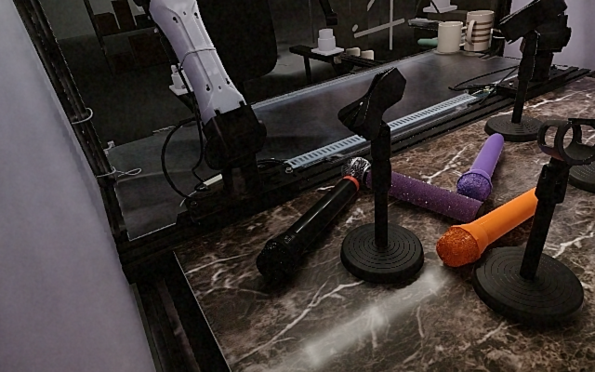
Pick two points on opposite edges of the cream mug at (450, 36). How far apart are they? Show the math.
Physical size ≈ 7.5 cm
Edge pixels: (437, 36), (460, 37)
Size in pixels = √((460 − 437)² + (37 − 36)²) = 23 px
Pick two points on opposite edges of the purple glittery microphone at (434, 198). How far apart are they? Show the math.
Physical size ≈ 3.6 cm
Edge pixels: (431, 209), (439, 187)
Size in pixels = √((439 − 431)² + (209 − 187)²) = 23 px
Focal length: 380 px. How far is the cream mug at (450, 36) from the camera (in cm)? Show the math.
Distance = focal length × physical size ÷ size in pixels = 380 × 7.5 ÷ 23 = 123.9 cm
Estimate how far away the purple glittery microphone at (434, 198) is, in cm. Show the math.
Distance = focal length × physical size ÷ size in pixels = 380 × 3.6 ÷ 23 = 59.5 cm
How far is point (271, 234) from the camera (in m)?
0.592
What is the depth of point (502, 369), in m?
0.372
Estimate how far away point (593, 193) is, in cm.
58.4
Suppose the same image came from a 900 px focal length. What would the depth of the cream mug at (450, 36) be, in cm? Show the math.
Distance = focal length × physical size ÷ size in pixels = 900 × 7.5 ÷ 23 = 293.5 cm
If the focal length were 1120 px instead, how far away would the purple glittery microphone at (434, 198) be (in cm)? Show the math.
Distance = focal length × physical size ÷ size in pixels = 1120 × 3.6 ÷ 23 = 175.3 cm
